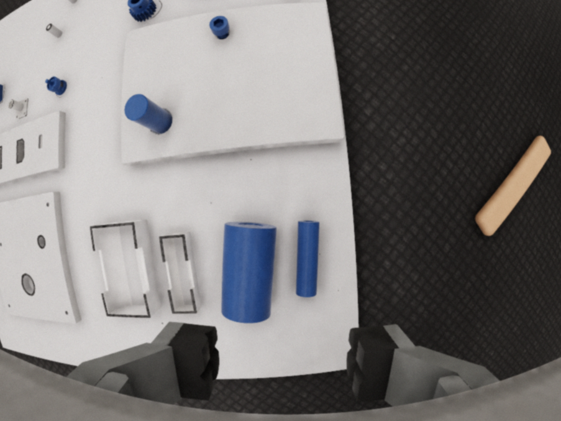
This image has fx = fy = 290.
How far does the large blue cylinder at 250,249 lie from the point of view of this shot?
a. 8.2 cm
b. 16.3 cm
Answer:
b. 16.3 cm
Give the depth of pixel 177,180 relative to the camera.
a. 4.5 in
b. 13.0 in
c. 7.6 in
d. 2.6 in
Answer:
c. 7.6 in
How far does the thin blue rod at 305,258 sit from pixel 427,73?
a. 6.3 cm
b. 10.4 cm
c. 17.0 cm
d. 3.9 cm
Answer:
c. 17.0 cm
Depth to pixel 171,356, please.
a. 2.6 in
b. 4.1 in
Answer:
a. 2.6 in
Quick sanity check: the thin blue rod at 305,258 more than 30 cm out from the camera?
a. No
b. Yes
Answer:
a. No
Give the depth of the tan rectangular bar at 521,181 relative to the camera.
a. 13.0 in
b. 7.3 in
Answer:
b. 7.3 in
